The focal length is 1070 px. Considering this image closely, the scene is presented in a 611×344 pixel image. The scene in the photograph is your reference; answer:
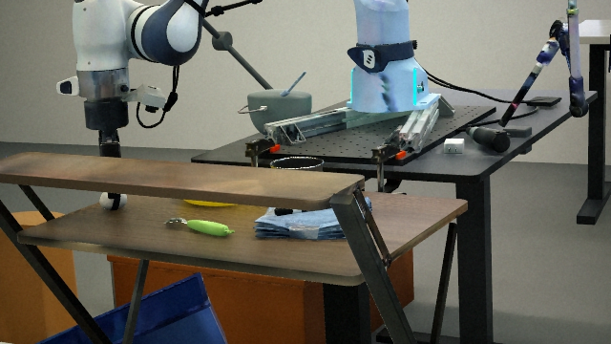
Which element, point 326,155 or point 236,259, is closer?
point 236,259

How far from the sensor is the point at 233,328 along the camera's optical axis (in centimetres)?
285.8

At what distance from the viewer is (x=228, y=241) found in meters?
1.653

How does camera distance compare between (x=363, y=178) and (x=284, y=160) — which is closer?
(x=363, y=178)

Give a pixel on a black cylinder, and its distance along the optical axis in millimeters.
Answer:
[502, 142], 2016 millimeters

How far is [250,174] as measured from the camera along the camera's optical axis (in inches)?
59.54

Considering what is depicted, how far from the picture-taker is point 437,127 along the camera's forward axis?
226.4 centimetres

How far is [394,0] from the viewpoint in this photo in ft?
7.194

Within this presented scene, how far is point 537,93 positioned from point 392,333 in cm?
135.5

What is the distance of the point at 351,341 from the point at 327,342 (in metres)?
0.055

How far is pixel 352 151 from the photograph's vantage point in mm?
2061

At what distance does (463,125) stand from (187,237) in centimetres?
81.8

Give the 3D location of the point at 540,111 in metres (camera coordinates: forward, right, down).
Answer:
(2.472, 0.546, -0.141)

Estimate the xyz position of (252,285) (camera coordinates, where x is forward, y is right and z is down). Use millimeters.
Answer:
(2797, -139, 297)

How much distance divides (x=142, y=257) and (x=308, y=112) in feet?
2.393

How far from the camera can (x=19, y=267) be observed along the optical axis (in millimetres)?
2875

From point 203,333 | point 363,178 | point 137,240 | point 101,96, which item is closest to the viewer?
point 363,178

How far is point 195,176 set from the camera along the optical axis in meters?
1.520
